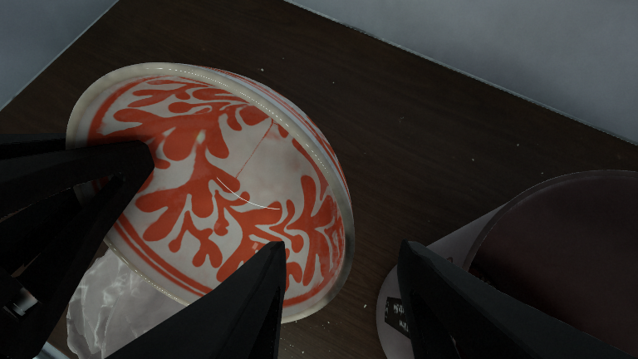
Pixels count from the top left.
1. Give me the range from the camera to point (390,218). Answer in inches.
17.9
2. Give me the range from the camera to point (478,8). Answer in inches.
18.2
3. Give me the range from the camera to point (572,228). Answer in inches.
10.0
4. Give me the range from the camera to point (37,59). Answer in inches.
23.4
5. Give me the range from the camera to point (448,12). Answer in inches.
19.3
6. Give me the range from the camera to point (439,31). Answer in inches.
20.7
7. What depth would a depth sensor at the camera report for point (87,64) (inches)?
21.8
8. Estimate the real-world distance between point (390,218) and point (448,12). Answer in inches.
14.2
